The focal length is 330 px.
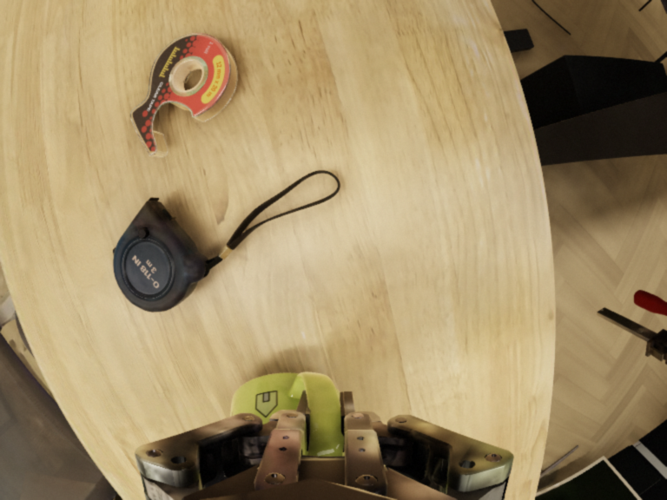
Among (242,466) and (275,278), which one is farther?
(275,278)

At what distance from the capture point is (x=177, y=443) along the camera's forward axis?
9.7 cm

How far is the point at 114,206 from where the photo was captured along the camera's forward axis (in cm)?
21.6

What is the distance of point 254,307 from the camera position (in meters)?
0.229

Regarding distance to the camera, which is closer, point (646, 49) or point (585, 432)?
point (646, 49)

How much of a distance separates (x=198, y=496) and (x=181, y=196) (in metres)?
0.192

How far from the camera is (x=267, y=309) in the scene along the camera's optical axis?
230mm

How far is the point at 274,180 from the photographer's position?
0.214 metres

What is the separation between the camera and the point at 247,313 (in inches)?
9.07

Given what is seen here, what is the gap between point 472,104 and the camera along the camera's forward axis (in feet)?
0.667

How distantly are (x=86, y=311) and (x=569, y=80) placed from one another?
798 mm

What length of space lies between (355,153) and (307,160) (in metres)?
0.032

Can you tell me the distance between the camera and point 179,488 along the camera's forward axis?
8.1 centimetres

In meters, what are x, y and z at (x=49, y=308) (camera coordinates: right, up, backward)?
(-0.271, -0.056, -0.233)

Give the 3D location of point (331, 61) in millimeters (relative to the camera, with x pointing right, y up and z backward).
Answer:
(-1, 127, -199)

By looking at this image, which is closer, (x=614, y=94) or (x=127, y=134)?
(x=127, y=134)

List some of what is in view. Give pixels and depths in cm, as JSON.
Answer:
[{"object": "dark blue tape measure", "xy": [177, 266], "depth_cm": 19.1}]

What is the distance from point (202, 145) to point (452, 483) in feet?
0.762
